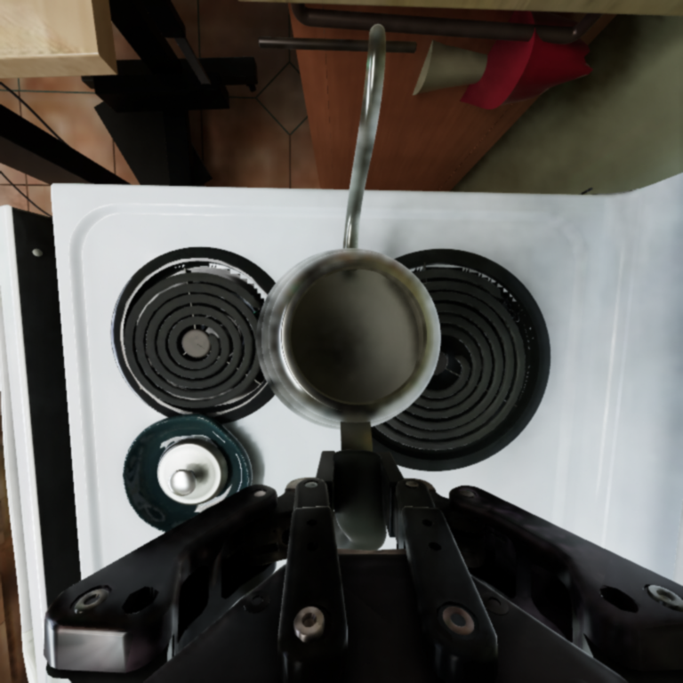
> Need depth of the silver gooseneck kettle @ (341, 372) from the camera. Report lengths in mm.
237 mm.
> what is distance of the kettle lid @ (190, 464) to the camera
Report lengths in mm.
296 mm.
> Let me check the distance from the silver gooseneck kettle @ (341, 372) to the kettle lid @ (190, 464). Report lengths in mm.
200 mm.
> Depth to point (622, 343), please. Report lengths in mm.
292 mm.
> What's the distance to point (111, 462) from the camera position? Report lengths in mm.
310 mm.
> How far into the scene is point (601, 348), counting from the camera? Report lengths in mm.
302 mm.
